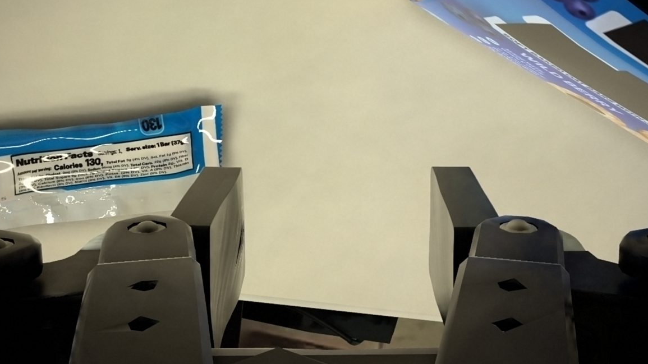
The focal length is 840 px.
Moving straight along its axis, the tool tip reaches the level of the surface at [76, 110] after 218 mm.
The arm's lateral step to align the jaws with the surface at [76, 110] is 122 mm left.
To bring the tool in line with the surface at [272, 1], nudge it left.
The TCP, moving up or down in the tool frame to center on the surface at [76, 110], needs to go 22 mm down.
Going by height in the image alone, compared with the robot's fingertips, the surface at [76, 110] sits higher.
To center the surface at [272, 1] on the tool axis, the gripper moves 33 mm left and 26 mm up.
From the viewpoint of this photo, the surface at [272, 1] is 377 mm away.
